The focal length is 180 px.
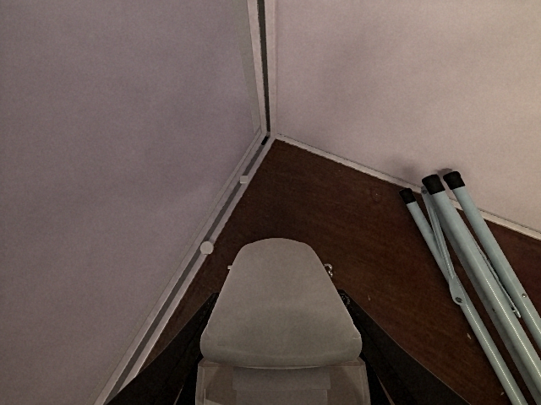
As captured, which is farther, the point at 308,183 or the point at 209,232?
the point at 308,183

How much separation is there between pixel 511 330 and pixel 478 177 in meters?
0.177

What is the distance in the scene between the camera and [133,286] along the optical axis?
20.4cm

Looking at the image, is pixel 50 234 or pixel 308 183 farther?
pixel 308 183

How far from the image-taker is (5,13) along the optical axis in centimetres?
7.0

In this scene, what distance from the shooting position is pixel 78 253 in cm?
13.3

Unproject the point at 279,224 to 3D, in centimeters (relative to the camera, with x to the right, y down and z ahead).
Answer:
(1.4, 3.6, 29.4)

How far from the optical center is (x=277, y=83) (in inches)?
9.93

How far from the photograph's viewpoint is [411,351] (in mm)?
233

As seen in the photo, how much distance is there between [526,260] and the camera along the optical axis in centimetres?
26.3

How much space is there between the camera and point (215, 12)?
151 millimetres

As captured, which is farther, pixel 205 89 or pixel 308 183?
pixel 308 183

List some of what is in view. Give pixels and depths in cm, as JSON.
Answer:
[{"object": "white metronome", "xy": [277, 294], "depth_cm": 5.5}, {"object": "music stand", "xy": [491, 293], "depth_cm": 18.7}]

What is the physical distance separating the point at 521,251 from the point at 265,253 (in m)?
0.409

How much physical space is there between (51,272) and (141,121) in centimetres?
12.0

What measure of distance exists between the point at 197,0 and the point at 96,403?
1.450 feet

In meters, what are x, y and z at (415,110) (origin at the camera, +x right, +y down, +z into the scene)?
(0.164, -0.105, 0.205)

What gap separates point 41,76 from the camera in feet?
0.275
